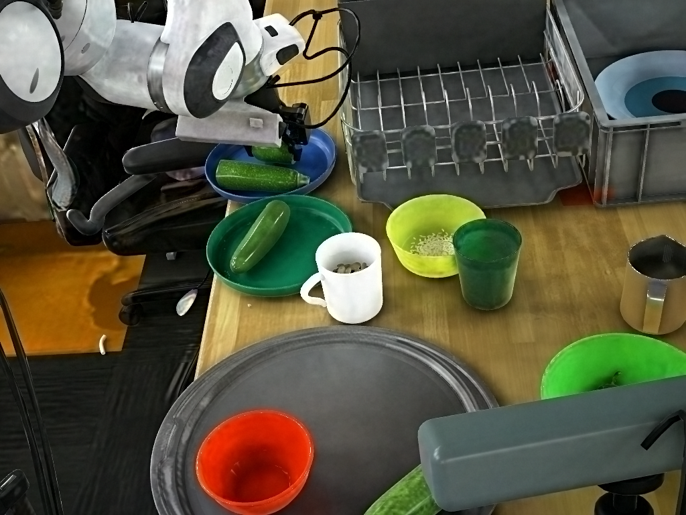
A straight line from the white mug at <344, 289> to the zucchini at <272, 175> would be 28.7 centimetres long.
The z-distance from the camera to the white mug at <344, 289> is 100.0 centimetres.
The camera is separated from point <352, 102> by 134.2 centimetres.
The Euclidean distance from the red bowl at <251, 448> to the dark green cup at <477, 243> measures 35.3 centimetres.
Measured point to point, point <352, 102> and the grey dish rack at <412, 149> are 26.1 centimetres apart.
The red bowl at <251, 448> sits 89.6 centimetres from the camera.
